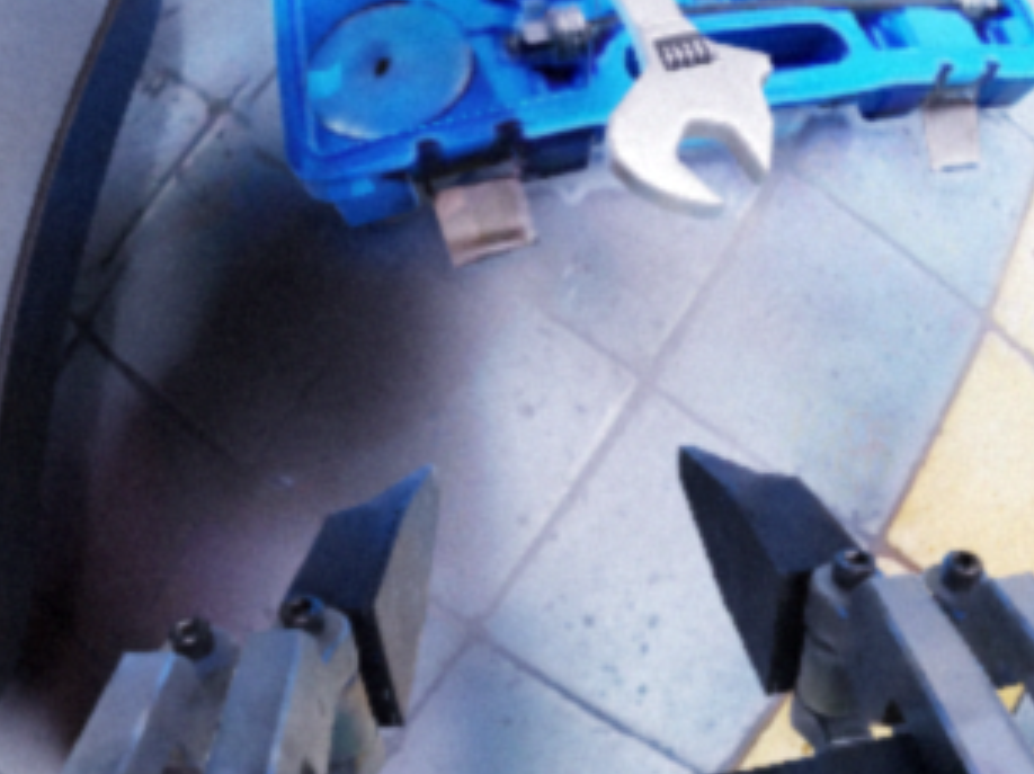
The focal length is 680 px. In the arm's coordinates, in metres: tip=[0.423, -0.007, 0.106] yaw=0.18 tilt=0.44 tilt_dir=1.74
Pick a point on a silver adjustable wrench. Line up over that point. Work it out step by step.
Silver adjustable wrench: pixel (670, 89)
Spot straight below the gripper: (548, 478)
Offset right in the picture ≈ 0.049 m
Offset up in the picture ≈ 0.118 m
Picture right, in the arm's axes = (cos(yaw), sin(yaw)) = (cos(0.18), sin(0.18)) = (0.984, 0.179)
Picture up, in the arm's axes = (-sin(yaw), cos(yaw)) = (-0.179, 0.984)
Move = offset right * picture right + offset up * picture up = 0.049 * (0.984, 0.179) + 0.118 * (-0.179, 0.984) = (0.027, 0.125) m
Target = tip + move = (0.423, -0.007) + (0.027, 0.125) = (0.450, 0.118) m
Distance to move = sqrt(0.027^2 + 0.125^2) = 0.128 m
Lined up before moving (within 0.02 m)? 0.128 >= 0.02, so no
